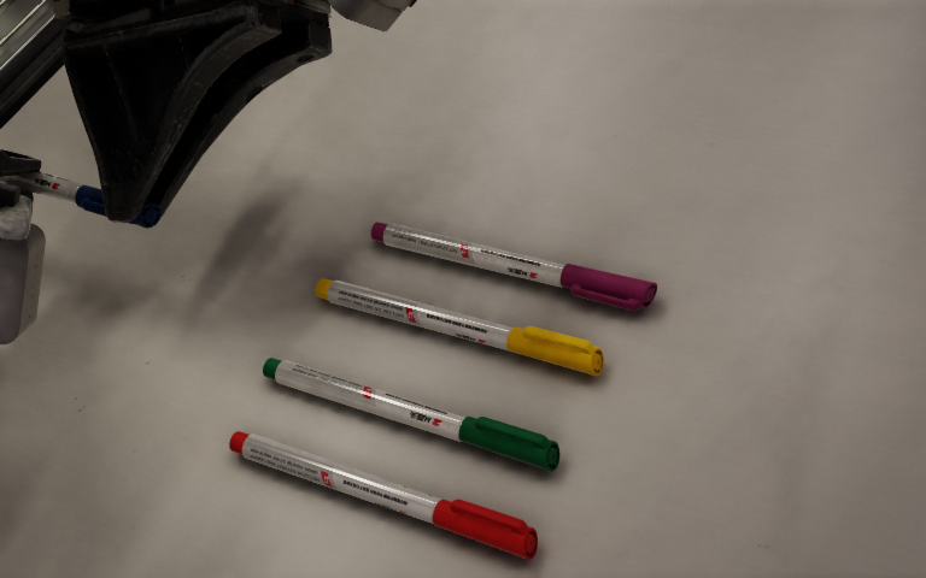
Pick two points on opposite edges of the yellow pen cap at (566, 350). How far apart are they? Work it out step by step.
Actual size ~ 4.2 cm
Edges: (508, 334), (603, 361)
Size in the image = sqrt((603 - 508)**2 + (361 - 334)**2) = 99 px
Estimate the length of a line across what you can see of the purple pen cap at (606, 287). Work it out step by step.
Actual size ~ 4.2 cm
Edges: (560, 278), (653, 298)
Size in the image = sqrt((653 - 560)**2 + (298 - 278)**2) = 95 px
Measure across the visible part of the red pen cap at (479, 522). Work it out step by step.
Actual size ~ 4.2 cm
Edges: (435, 506), (537, 544)
Size in the image = sqrt((537 - 435)**2 + (544 - 506)**2) = 109 px
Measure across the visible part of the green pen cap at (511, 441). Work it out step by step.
Actual size ~ 4.3 cm
Edges: (460, 424), (559, 457)
Size in the image = sqrt((559 - 460)**2 + (457 - 424)**2) = 104 px
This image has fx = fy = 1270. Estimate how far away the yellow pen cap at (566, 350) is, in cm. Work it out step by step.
Distance from the camera = focal length * actual size / size in the image = 1270 * 4.2 / 99 = 53.9 cm
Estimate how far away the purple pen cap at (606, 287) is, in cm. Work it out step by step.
Distance from the camera = focal length * actual size / size in the image = 1270 * 4.2 / 95 = 56.1 cm
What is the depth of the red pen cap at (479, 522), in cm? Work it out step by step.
Distance from the camera = focal length * actual size / size in the image = 1270 * 4.2 / 109 = 48.9 cm
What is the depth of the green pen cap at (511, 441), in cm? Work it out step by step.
Distance from the camera = focal length * actual size / size in the image = 1270 * 4.3 / 104 = 52.5 cm
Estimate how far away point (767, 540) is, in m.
0.476
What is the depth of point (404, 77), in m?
0.696
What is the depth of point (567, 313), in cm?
56.6
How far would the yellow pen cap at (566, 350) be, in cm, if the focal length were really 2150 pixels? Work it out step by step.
Distance from the camera = focal length * actual size / size in the image = 2150 * 4.2 / 99 = 91.2 cm
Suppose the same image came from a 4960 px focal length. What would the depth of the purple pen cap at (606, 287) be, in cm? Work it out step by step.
Distance from the camera = focal length * actual size / size in the image = 4960 * 4.2 / 95 = 219.3 cm
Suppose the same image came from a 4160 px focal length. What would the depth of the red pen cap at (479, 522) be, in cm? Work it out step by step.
Distance from the camera = focal length * actual size / size in the image = 4160 * 4.2 / 109 = 160.3 cm
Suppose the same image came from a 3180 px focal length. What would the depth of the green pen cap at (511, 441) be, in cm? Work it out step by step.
Distance from the camera = focal length * actual size / size in the image = 3180 * 4.3 / 104 = 131.5 cm
